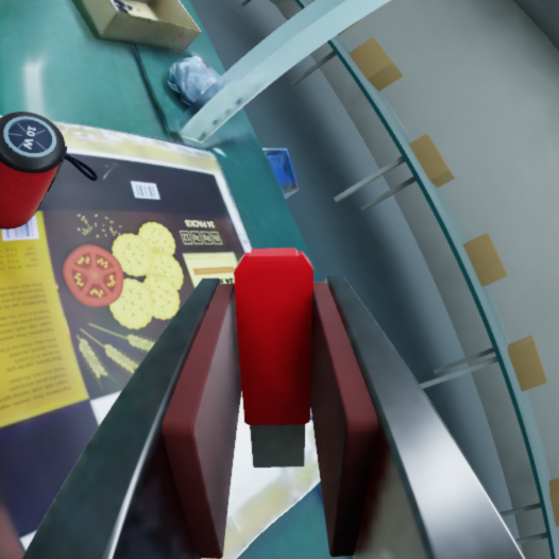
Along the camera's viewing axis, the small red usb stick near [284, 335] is 0.069m out.
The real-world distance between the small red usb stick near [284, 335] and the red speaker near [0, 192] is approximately 0.319m.
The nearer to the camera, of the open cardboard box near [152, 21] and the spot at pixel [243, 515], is the spot at pixel [243, 515].
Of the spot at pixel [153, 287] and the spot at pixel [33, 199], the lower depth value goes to the spot at pixel [33, 199].
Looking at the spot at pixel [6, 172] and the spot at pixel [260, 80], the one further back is the spot at pixel [260, 80].
